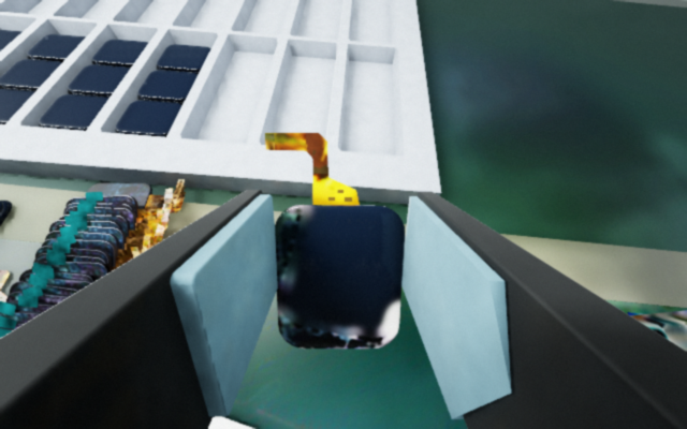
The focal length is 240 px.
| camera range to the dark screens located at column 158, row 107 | 20.9 centimeters |
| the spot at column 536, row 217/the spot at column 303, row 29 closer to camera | the spot at column 536, row 217 |
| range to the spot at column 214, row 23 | 28.6 centimeters |
